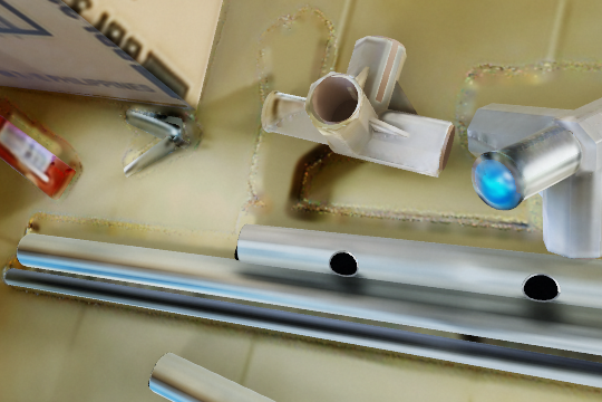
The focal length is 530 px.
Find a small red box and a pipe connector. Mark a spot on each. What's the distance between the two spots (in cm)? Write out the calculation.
Small red box: at (21, 147), depth ≈ 34.4 cm
Pipe connector: at (387, 125), depth ≈ 24.2 cm
Offset across the image ≈ 21.6 cm
Depth offset = 34.4 − 24.2 = 10.2 cm
Total distance = √(offset across the image² + depth offset²) = √(21.6² + 10.2²) = 23.9 cm
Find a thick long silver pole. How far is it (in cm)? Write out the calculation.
Pixel: (232, 277)
Opposite edges: (324, 312), (330, 273)
Size in pixels = √((330 − 324)² + (312 − 273)²) = 39 px
Physical size ≈ 1.9 cm
Depth = focal length × physical size / size in pixels = 530 × 1.9 / 39 = 25.8 cm
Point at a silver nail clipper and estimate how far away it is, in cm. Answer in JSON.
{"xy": [153, 121], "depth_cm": 32.0}
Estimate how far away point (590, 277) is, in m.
0.22
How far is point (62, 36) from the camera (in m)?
0.24
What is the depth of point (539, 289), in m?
0.22
